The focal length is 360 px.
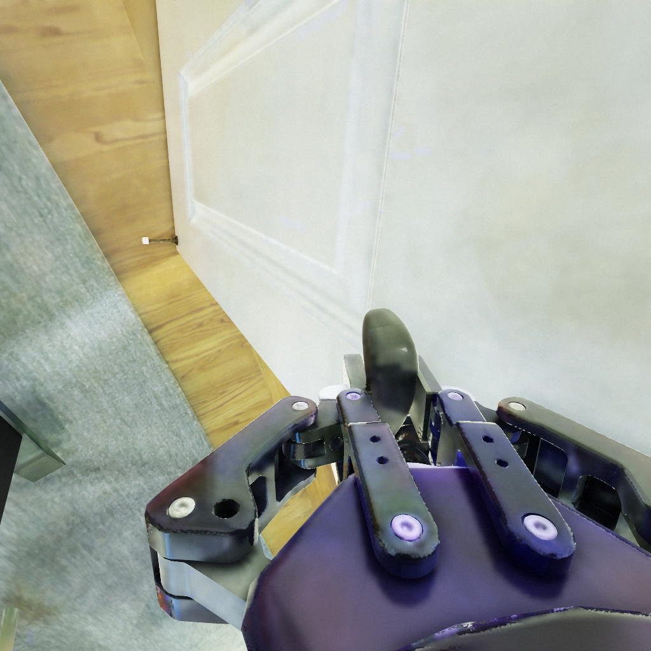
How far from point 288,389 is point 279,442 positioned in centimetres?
27.8

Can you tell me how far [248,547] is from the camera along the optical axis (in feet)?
0.247

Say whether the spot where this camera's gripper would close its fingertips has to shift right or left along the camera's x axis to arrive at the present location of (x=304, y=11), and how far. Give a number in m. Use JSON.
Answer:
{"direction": "left", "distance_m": 0.041}

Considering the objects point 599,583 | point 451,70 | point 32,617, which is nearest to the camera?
point 599,583

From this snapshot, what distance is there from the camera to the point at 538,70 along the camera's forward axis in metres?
0.128

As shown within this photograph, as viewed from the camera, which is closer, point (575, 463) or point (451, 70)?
point (575, 463)

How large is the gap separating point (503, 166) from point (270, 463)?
139mm

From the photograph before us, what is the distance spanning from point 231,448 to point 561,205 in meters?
0.134

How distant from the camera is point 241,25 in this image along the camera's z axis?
37.5 cm

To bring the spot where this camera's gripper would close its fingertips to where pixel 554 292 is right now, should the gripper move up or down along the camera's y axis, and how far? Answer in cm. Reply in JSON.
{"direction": "up", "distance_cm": 3.6}

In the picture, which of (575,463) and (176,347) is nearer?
(575,463)

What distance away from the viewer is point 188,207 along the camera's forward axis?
28.50 inches

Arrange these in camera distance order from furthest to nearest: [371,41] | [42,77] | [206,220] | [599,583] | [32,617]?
[32,617]
[42,77]
[206,220]
[371,41]
[599,583]

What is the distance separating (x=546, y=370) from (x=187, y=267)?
971 millimetres

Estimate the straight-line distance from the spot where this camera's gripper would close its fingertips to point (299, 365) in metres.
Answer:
0.182

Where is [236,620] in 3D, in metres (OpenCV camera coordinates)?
(-0.017, 0.057, 0.071)

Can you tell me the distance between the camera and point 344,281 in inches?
10.42

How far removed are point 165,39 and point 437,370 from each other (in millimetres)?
854

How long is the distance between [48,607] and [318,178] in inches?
62.27

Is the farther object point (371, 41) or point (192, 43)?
point (192, 43)

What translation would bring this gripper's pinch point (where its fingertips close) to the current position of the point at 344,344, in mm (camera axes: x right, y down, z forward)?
(-12, -9, 97)

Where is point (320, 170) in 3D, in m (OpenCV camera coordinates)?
(-0.004, -0.113, 0.265)

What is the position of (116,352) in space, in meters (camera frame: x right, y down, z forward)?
(-0.552, 0.071, 0.965)

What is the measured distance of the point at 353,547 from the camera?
72mm

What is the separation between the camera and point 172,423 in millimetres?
1123

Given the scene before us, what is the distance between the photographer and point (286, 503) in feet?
5.011

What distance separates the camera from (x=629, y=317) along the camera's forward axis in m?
0.114
